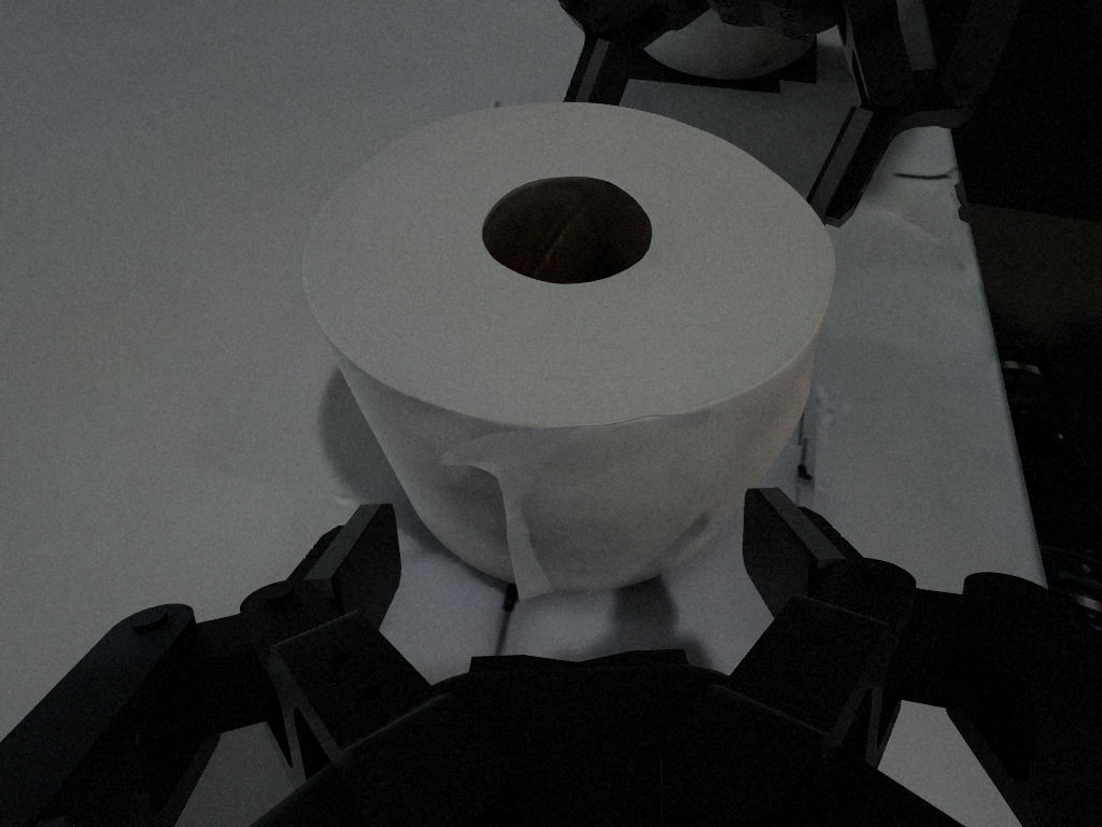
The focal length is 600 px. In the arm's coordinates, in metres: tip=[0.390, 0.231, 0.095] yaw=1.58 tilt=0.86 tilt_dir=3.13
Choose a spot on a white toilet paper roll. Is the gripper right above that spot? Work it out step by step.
White toilet paper roll: at (470, 264)
Going straight down, the gripper lands at: (568, 564)
Offset right in the picture ≈ -0.023 m
Offset up in the picture ≈ 0.054 m
Picture right, in the arm's axes = (cos(yaw), sin(yaw)) = (cos(1.58), sin(1.58)) = (-0.009, 1.000)
Picture up, in the arm's axes = (-sin(yaw), cos(yaw)) = (-1.000, -0.009)
Move = offset right × picture right + offset up × picture up = -0.023 × (-0.009, 1.000) + 0.054 × (-1.000, -0.009) = (-0.054, -0.023) m
Target = tip + move = (0.390, 0.231) + (-0.054, -0.023) = (0.336, 0.208) m
Length of the move = √((-0.054)² + (-0.023)²) = 0.059 m
Lined up (within 0.02 m)? 0.059 ≥ 0.02, so no
